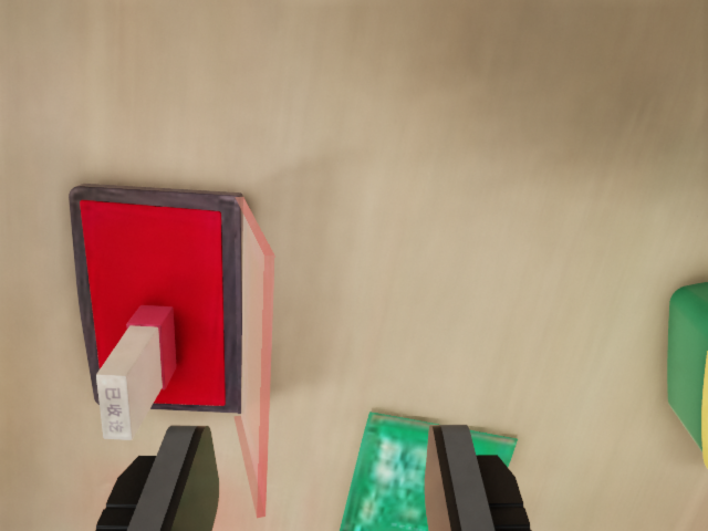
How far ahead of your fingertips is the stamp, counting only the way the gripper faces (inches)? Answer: 4.6
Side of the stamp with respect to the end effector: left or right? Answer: left
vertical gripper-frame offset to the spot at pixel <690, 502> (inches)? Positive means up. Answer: -8.8
